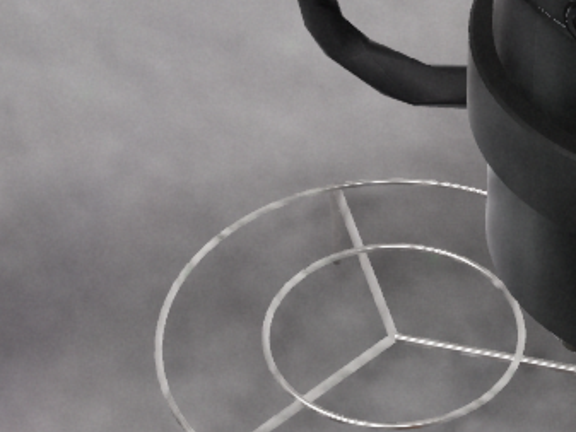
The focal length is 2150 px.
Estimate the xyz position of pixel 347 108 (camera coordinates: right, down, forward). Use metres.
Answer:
(0.017, -0.030, 0.610)

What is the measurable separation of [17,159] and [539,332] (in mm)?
157

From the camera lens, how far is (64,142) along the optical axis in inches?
23.81

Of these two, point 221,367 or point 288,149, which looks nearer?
point 221,367

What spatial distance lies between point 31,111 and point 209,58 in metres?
0.06

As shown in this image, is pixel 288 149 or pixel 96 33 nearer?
pixel 288 149

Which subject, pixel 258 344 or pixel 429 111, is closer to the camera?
pixel 258 344

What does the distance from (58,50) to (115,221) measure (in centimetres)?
8.0

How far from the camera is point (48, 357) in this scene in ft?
1.77

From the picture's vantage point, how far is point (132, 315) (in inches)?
21.68

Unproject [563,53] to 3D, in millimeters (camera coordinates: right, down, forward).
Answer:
(31, -19, 246)

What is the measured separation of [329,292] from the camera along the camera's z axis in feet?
1.81

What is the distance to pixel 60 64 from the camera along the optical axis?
0.63m

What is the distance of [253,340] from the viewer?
54.2cm

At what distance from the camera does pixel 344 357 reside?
0.54 metres

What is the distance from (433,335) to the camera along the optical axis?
54.0 cm

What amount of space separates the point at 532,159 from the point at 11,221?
0.34m
